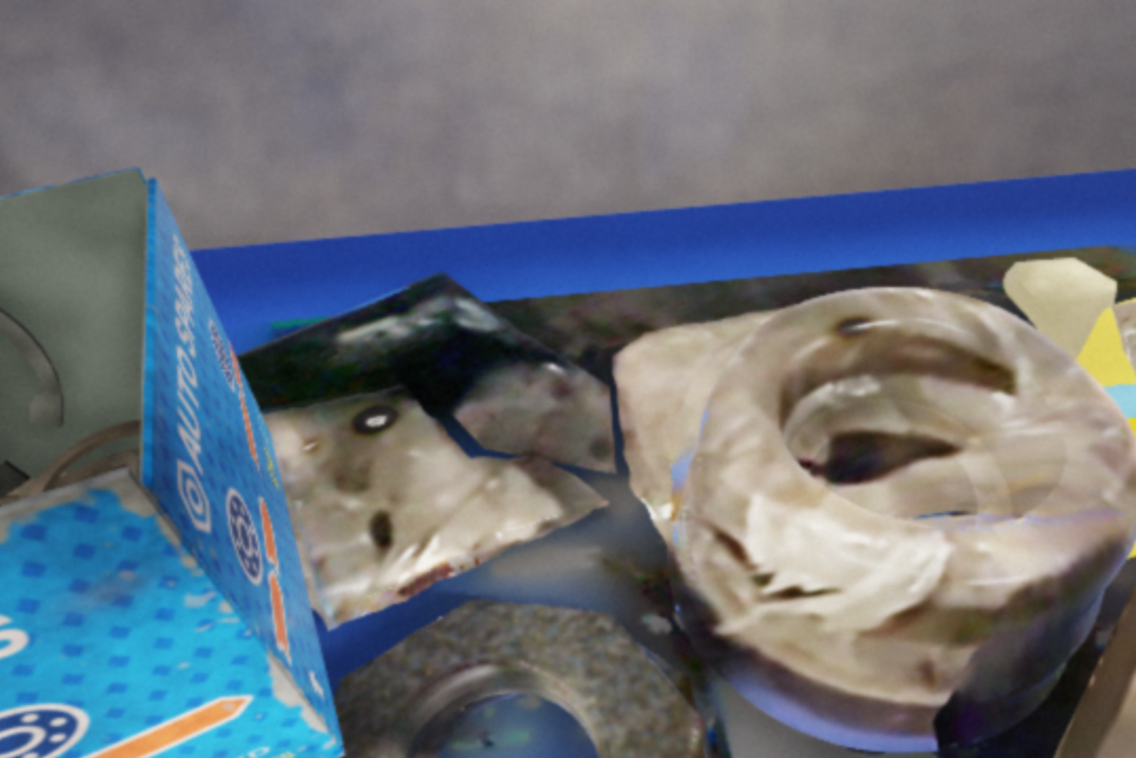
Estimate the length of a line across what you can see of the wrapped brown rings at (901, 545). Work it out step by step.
Physical span ~ 14.7 cm
Edge pixels: (849, 291), (943, 749)
Span in the image = sqrt((943 - 849)**2 + (749 - 291)**2) = 468 px
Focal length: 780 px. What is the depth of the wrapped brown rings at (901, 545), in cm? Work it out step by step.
Depth = focal length * physical span / span in the image = 780 * 14.7 / 468 = 24.5 cm
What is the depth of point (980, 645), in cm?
20.0
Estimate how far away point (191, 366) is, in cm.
18.2
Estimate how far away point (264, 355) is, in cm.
36.3
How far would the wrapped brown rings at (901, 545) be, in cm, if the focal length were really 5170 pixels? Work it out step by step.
Depth = focal length * physical span / span in the image = 5170 * 14.7 / 468 = 162.4 cm
